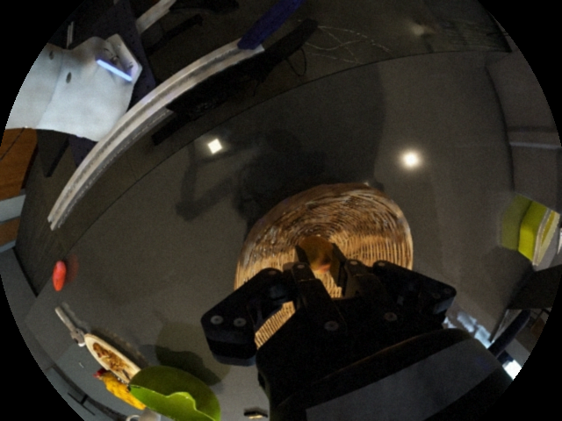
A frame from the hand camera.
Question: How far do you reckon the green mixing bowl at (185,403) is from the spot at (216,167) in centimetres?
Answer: around 49.6 centimetres

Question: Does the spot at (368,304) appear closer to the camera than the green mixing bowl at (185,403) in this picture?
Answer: yep

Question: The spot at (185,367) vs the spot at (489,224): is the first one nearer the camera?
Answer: nope

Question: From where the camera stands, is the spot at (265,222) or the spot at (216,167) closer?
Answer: the spot at (265,222)

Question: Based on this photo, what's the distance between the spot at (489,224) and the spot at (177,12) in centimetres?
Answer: around 66.5 centimetres

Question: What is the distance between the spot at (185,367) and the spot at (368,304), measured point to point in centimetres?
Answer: around 38.1 centimetres

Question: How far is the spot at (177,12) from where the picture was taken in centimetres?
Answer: around 19.6 centimetres

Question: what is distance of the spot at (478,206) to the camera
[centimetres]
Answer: around 19.4 centimetres

